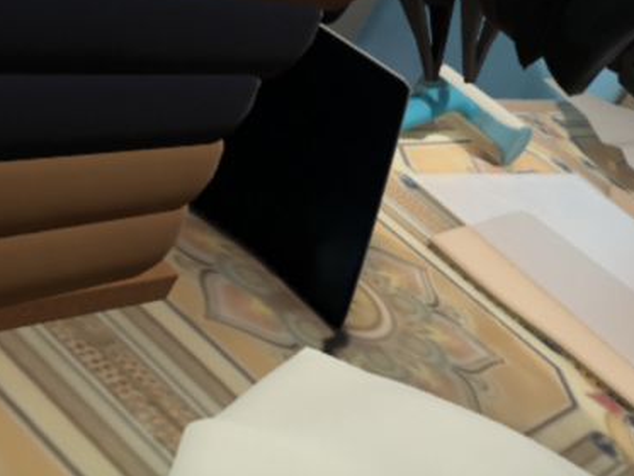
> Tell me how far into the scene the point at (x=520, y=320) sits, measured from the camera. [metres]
Looks like 0.792 m.
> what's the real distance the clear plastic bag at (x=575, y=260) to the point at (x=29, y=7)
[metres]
Approximately 0.614 m.
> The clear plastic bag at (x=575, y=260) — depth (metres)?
Roughly 0.920 m.
